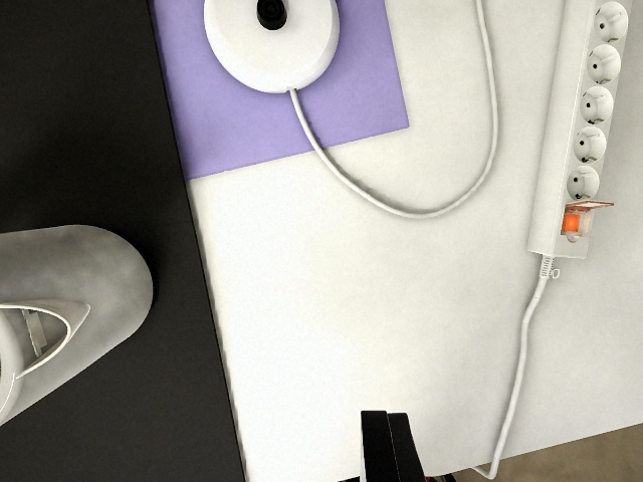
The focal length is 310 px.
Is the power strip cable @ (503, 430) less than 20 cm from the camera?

no

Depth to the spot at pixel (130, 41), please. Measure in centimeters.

31.9

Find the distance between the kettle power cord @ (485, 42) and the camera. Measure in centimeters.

33.5

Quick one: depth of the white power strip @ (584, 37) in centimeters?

30.8

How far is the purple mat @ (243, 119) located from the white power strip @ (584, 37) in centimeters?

37.3

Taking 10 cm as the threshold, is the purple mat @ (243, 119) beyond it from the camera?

yes

